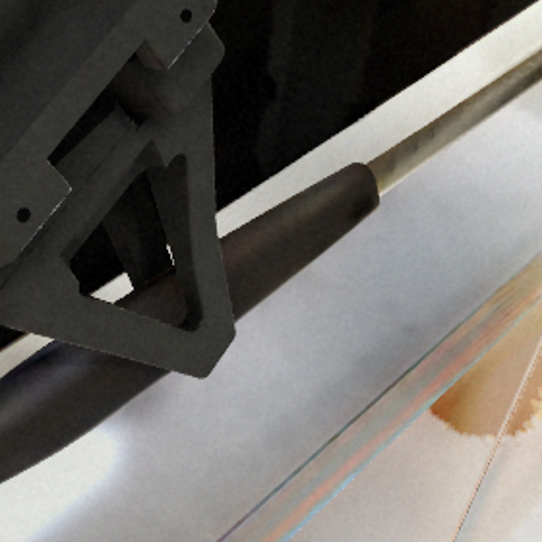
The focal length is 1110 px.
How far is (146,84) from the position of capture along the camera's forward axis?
7.88 inches

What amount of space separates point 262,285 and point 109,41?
110 millimetres

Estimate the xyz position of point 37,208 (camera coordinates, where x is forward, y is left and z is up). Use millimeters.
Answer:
(176, 37, 10)

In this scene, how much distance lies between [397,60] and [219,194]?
10.7 cm

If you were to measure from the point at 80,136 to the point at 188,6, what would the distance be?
3.5 cm

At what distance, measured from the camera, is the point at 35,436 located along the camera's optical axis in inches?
9.44

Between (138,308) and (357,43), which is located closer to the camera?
(138,308)

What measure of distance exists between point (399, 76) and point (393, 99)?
1.4 centimetres

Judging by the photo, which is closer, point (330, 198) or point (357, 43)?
point (330, 198)

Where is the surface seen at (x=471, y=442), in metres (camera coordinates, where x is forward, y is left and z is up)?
(0.663, -0.119, -0.102)

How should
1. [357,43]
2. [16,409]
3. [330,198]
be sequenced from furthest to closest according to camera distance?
1. [357,43]
2. [330,198]
3. [16,409]

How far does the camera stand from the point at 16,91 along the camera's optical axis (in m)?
0.182

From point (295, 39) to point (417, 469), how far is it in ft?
0.852

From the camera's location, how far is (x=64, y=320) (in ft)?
0.708

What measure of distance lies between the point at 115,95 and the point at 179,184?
30 mm

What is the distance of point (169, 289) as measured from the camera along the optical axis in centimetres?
26.1

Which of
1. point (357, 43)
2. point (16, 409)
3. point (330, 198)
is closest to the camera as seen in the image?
point (16, 409)

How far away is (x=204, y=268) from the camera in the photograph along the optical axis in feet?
0.829

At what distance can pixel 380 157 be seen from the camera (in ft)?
1.018

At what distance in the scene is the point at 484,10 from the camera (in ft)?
1.523

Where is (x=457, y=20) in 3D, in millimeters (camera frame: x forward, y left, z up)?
(457, -77, 104)

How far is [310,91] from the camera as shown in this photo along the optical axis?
1.363ft

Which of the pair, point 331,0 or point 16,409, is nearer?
point 16,409
